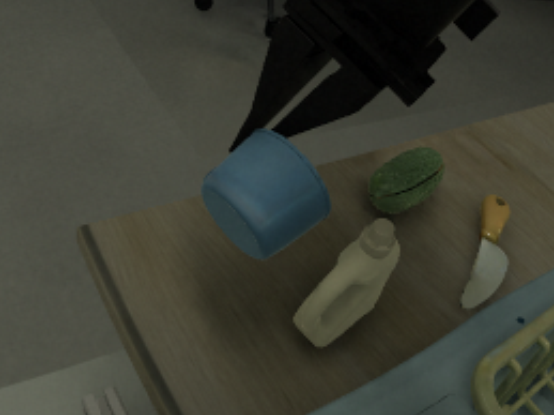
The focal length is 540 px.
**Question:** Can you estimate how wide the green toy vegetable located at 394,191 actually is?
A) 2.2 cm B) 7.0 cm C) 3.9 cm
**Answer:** C

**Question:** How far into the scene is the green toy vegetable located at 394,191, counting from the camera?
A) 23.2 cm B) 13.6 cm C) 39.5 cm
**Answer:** C

